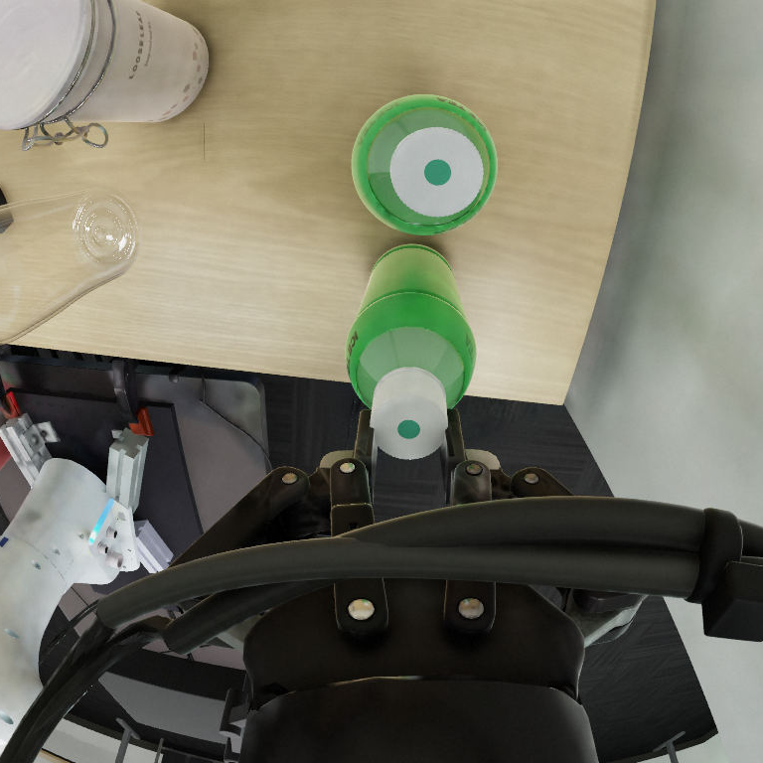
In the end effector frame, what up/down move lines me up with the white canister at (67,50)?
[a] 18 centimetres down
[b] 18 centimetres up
b
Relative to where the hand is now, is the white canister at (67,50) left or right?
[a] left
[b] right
a
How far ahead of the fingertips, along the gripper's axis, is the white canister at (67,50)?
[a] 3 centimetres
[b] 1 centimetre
a
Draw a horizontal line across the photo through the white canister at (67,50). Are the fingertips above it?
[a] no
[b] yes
a
